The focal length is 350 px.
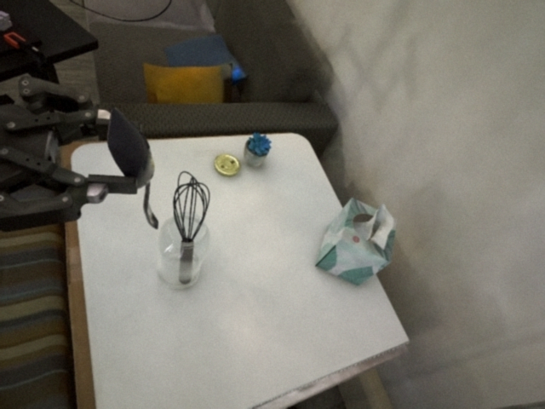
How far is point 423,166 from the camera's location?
2.944 feet

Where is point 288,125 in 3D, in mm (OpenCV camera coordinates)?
(49, -247, 1086)

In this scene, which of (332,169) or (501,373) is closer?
(501,373)

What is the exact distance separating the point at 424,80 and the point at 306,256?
0.530 m

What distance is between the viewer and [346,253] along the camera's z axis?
698 mm

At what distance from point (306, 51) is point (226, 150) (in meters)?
0.497

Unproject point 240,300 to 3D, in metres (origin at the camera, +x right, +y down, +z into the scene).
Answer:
(-0.063, 0.188, 0.678)

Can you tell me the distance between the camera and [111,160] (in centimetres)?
76.0

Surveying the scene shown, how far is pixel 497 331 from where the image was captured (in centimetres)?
77.3

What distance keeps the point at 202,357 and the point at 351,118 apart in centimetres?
84.8

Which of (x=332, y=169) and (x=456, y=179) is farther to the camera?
(x=332, y=169)

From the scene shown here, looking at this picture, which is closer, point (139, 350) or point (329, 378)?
point (139, 350)

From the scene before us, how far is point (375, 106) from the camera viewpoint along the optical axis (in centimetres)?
102.3

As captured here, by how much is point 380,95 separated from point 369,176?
0.797ft

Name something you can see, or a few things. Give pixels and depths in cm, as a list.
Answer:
- black whisk (180, 187): 48.5 cm
- black utensil (129, 137): 28.6 cm
- tissue (380, 223): 71.5 cm
- gold jar lid (233, 164): 84.7 cm
- blue succulent (255, 157): 83.2 cm

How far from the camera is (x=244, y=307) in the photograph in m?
0.673

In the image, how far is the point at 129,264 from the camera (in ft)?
2.135

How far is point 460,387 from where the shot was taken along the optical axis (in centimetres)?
88.0
